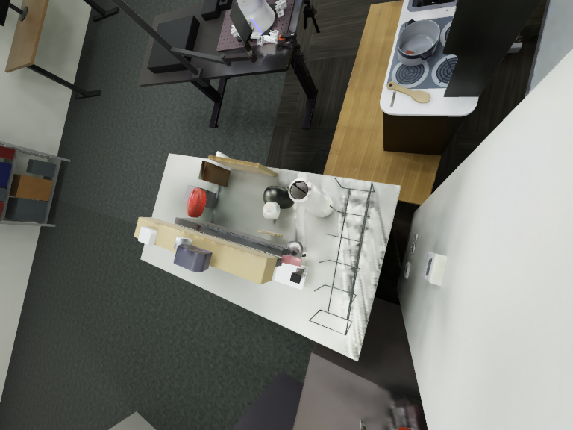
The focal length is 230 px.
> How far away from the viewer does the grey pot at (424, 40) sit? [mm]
About 804 millimetres
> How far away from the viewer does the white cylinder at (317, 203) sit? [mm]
About 537 millimetres
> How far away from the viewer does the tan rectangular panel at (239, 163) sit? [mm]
About 663 millimetres
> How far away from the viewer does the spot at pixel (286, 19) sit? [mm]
About 1166 millimetres
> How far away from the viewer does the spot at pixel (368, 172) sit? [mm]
About 1337 millimetres
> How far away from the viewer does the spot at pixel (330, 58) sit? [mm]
About 1912 millimetres
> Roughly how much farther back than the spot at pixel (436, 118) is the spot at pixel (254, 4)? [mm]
About 175 millimetres
